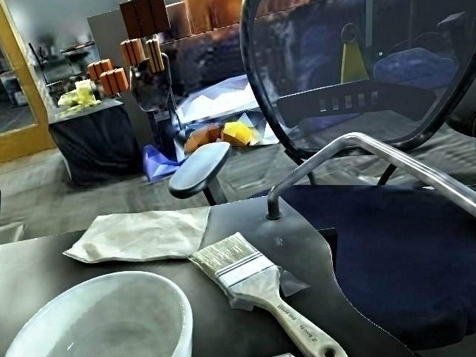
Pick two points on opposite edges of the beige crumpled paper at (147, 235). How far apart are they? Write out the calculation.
Physical span ≈ 16.7 cm
Edges: (76, 242), (204, 231)
Span in the image = sqrt((204 - 76)^2 + (242 - 231)^2) = 128 px
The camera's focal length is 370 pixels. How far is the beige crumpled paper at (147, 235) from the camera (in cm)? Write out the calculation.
Depth = focal length * physical span / span in the image = 370 * 16.7 / 128 = 48.3 cm
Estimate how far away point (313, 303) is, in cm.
31.3
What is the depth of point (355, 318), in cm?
29.0
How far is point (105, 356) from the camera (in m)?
0.304
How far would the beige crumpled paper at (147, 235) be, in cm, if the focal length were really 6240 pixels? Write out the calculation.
Depth = focal length * physical span / span in the image = 6240 * 16.7 / 128 = 814.1 cm
